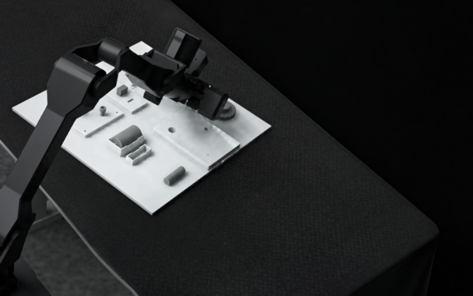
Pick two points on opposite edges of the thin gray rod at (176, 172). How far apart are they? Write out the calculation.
True span ≈ 5.1 cm
Edges: (164, 183), (184, 167)
Apparent span = √((184 − 164)² + (183 − 167)²) = 26 px
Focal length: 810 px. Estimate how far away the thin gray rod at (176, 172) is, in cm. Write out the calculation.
Depth = focal length × true span / apparent span = 810 × 5.1 / 26 = 158.9 cm
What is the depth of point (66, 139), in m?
1.592
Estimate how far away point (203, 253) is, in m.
1.454
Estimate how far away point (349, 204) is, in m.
1.625
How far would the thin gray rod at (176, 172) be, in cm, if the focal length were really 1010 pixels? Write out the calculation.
Depth = focal length × true span / apparent span = 1010 × 5.1 / 26 = 198.1 cm
